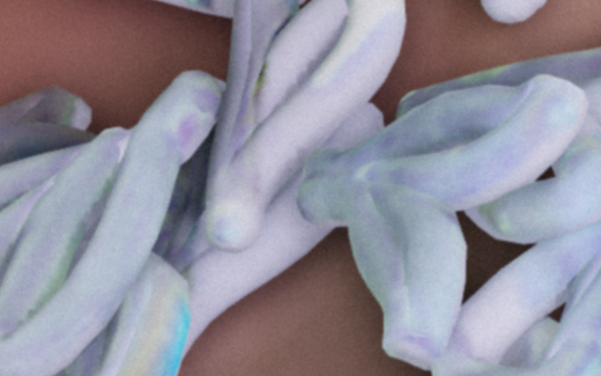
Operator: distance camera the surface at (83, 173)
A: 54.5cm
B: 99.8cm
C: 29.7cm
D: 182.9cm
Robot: A
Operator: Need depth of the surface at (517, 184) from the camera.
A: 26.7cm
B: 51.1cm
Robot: B
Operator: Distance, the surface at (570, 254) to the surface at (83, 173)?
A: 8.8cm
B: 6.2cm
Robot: B
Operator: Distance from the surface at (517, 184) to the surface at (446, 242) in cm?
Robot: 0.9cm
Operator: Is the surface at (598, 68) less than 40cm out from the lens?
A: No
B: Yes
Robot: A
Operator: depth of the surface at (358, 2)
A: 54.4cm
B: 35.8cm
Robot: A
